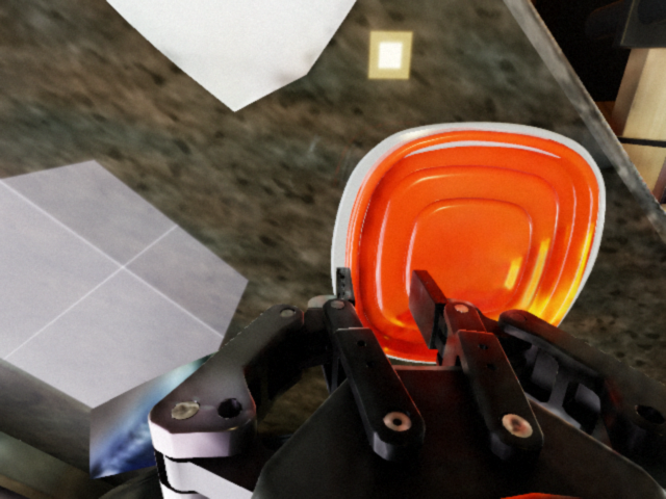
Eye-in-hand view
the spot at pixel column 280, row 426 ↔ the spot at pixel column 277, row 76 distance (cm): 36.2
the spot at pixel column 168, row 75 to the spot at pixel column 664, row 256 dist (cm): 46.9
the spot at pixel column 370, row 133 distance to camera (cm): 27.0
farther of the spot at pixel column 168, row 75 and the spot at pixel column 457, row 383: spot at pixel column 168, row 75
